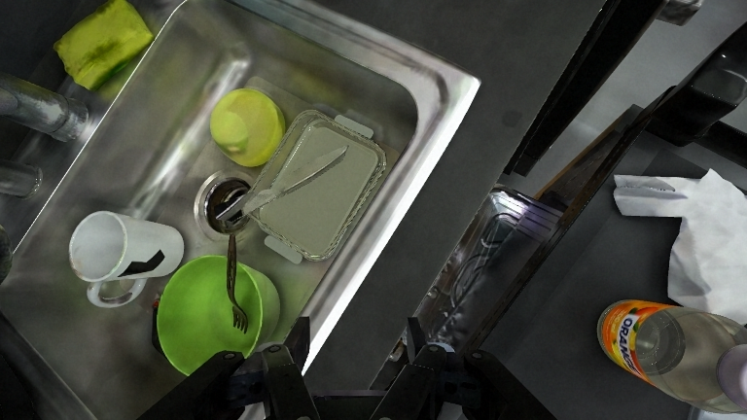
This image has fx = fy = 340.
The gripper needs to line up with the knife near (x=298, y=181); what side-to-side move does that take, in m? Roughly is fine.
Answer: Probably 0.10 m to the left.
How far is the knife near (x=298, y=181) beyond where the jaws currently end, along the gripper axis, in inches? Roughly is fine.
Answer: Roughly 11 in.
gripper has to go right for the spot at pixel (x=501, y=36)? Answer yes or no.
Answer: yes
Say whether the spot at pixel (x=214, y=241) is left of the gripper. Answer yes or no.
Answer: yes
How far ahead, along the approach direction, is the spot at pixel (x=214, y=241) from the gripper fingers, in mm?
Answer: Looks like 319 mm.
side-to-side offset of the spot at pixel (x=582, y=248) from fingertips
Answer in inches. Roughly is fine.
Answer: Roughly 8 in to the right for the spot at pixel (x=582, y=248).
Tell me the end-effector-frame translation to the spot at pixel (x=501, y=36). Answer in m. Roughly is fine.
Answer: Measured from the fingertips in the gripper's own frame, the spot at pixel (x=501, y=36) lies 0.14 m to the right, 0.23 m up and 0.16 m forward.
